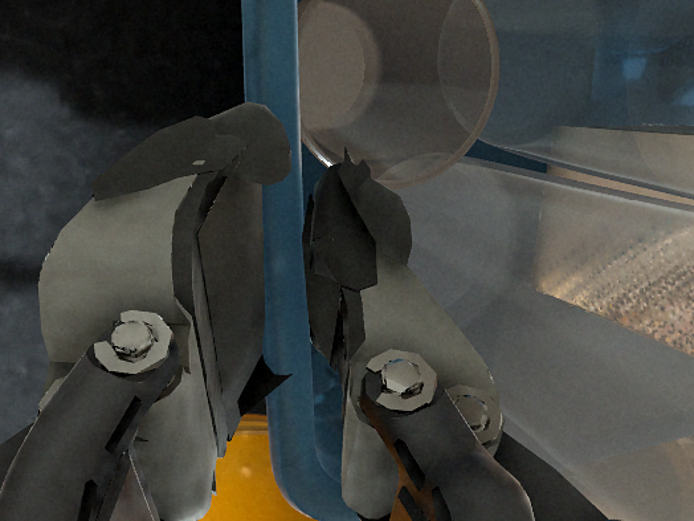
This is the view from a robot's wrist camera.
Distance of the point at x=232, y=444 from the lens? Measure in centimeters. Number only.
19.6
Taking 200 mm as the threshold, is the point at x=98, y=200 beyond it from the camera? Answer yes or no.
No.
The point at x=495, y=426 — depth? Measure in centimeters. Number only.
9.0
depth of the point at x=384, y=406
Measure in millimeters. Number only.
83
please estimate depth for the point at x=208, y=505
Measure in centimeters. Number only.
10.9
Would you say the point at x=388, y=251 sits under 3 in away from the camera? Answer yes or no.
No.
